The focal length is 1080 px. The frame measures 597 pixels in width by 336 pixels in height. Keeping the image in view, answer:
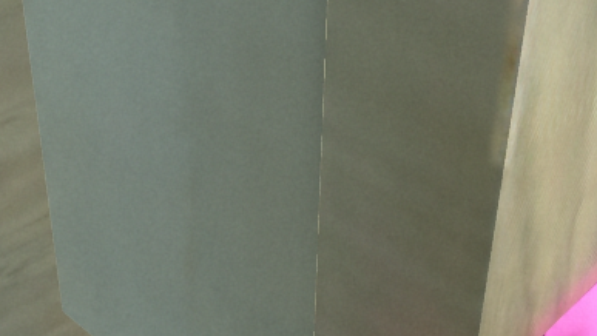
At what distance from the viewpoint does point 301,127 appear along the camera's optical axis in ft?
0.522

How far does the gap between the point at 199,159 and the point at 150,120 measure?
1.3 cm

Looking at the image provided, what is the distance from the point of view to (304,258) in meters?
0.172

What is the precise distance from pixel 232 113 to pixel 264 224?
0.019m

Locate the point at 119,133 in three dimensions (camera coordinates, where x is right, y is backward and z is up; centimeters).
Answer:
(-3.3, -19.8, 0.6)

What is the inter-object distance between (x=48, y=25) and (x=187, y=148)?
1.59 inches

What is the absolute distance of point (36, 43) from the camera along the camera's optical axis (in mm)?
207

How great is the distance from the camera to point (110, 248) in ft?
0.717

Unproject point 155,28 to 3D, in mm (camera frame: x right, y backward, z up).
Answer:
(-24, -176, 23)

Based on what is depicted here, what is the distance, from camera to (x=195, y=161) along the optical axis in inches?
7.21

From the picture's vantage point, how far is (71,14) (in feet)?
0.633

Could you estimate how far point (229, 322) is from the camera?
19.6 cm

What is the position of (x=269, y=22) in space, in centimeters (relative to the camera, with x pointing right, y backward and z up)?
(-0.4, -15.5, 2.1)

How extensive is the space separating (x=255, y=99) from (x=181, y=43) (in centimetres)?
1.7

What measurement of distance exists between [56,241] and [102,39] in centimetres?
6.3

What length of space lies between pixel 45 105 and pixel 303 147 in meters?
0.075

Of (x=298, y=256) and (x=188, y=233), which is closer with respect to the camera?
(x=298, y=256)

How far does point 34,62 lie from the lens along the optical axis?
21.0 cm

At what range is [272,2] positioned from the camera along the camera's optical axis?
0.501ft
